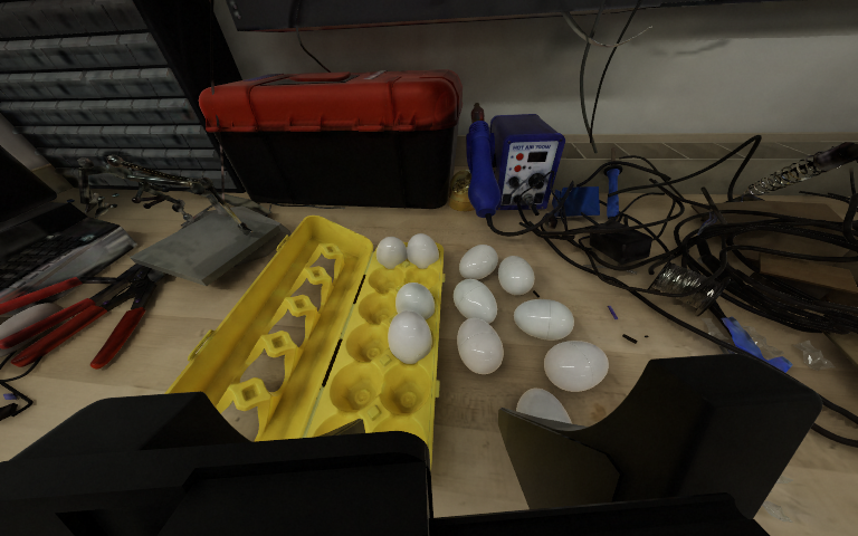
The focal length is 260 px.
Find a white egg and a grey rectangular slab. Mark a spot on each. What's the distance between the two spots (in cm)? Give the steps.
White egg: pixel (413, 344), depth: about 25.0 cm
Grey rectangular slab: pixel (202, 246), depth: about 40.7 cm
Gap in the image plane: about 35.1 cm
Depth gap = 40.7 - 25.0 = 15.7 cm
Straight-line distance = sqrt(gap in the image plane^2 + depth gap^2) = sqrt(35.1^2 + 15.7^2) = 38.5 cm
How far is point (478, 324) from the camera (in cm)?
27.3
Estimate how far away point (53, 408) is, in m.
0.268
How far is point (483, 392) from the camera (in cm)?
26.3
